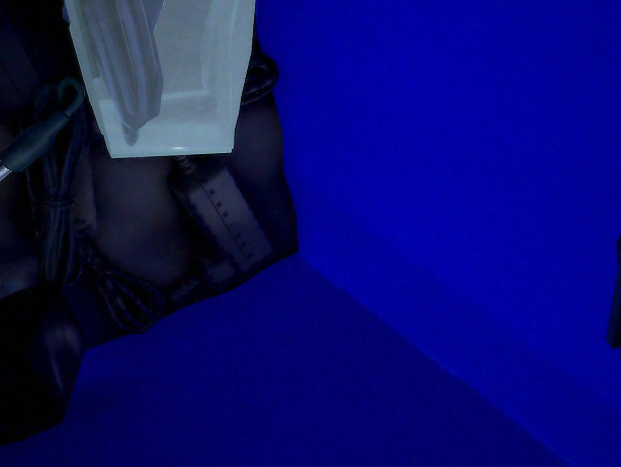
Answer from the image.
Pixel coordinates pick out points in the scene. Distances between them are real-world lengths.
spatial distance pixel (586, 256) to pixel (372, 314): 14.3 cm.
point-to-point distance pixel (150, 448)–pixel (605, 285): 18.9 cm.
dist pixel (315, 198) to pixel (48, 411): 16.5 cm.
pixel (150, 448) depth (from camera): 30.0 cm.
